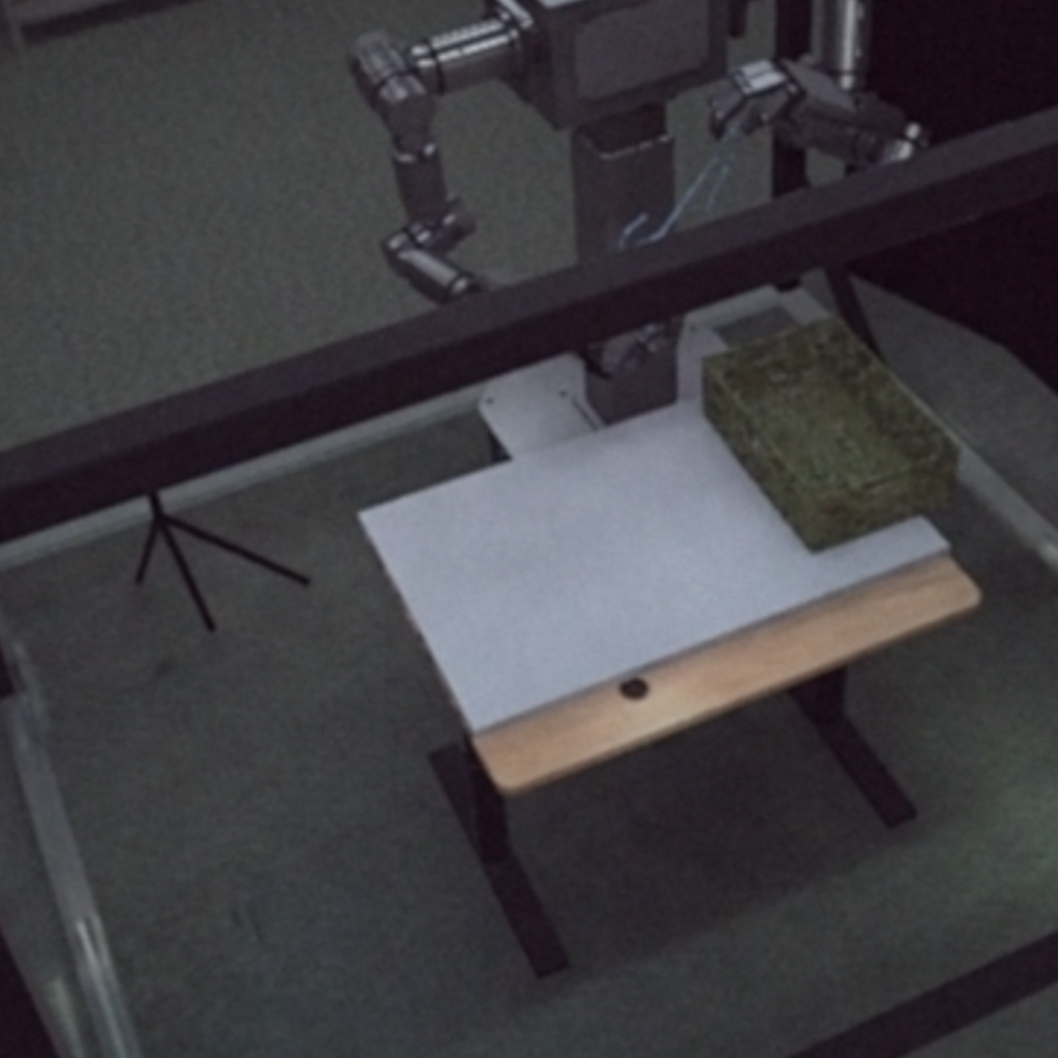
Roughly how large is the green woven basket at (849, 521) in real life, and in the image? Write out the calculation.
Physical size ~ 40.3 cm
Opposite edges: (757, 340), (902, 522)
Size in pixels = sqrt((902 - 757)**2 + (522 - 340)**2) = 233 px
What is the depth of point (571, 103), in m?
2.753
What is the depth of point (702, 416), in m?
2.977
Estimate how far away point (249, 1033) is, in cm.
284.6
